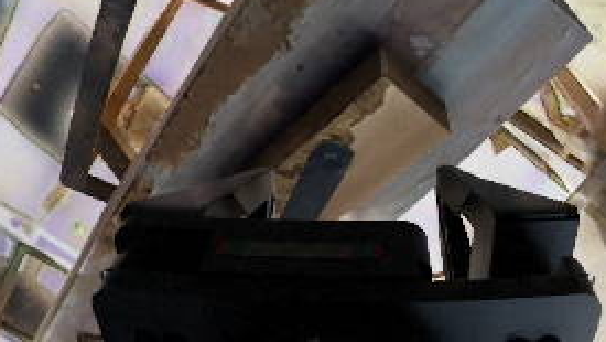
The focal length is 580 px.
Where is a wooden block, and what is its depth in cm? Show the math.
Position in the image: (393, 131)
Edge pixels: (313, 106), (383, 185)
Size in the image = sqrt((383 - 313)^2 + (185 - 106)^2) = 106 px
Actual size: about 6.4 cm
Distance from the camera = focal length * actual size / size in the image = 580 * 6.4 / 106 = 35.0 cm
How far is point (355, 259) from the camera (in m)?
0.111
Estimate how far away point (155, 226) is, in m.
0.120
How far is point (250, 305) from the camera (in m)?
0.102
